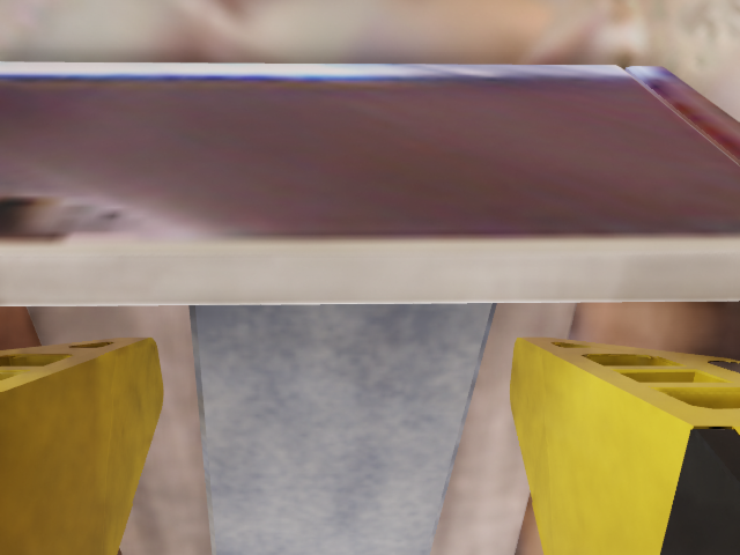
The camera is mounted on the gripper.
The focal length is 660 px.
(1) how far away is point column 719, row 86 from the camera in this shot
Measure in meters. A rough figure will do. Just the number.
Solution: 0.13
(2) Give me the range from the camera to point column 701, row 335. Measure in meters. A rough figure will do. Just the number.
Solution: 0.11
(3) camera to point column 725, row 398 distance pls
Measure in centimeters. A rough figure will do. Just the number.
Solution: 8
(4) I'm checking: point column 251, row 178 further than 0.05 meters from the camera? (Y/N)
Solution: Y
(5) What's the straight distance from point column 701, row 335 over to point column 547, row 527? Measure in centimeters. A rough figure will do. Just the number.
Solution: 4
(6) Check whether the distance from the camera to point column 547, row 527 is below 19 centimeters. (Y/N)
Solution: Y
